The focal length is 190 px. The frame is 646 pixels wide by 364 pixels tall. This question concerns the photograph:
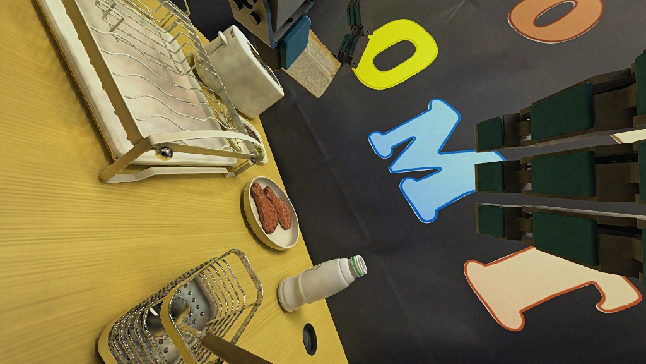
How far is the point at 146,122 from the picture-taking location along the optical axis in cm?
31.4

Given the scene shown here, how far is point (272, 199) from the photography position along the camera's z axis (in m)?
0.549

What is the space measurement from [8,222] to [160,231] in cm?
11.7

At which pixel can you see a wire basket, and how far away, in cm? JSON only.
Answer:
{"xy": [134, 344], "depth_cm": 15.9}

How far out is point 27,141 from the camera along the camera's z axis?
196 millimetres

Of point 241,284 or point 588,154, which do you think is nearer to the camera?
point 588,154

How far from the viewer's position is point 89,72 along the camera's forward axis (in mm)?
273

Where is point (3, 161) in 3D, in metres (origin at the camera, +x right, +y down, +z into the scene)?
(-0.299, -0.019, 0.177)

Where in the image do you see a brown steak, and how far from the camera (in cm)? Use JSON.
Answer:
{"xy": [265, 217], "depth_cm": 48.0}

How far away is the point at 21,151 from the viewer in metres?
0.189

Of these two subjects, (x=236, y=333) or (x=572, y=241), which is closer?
(x=572, y=241)

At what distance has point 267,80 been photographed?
0.608m

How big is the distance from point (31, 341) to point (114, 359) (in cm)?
5.8

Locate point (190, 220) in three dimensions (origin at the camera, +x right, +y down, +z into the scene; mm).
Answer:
(-220, 64, 315)

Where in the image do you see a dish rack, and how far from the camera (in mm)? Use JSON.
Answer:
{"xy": [130, 126], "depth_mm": 220}

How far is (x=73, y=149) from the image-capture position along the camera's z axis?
0.739ft

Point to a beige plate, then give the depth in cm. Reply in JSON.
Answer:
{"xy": [281, 241], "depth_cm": 51.3}

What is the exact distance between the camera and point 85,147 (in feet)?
0.776

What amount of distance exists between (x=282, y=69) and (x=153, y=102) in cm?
24.4

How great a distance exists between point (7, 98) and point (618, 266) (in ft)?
1.617

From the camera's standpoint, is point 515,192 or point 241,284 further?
point 241,284
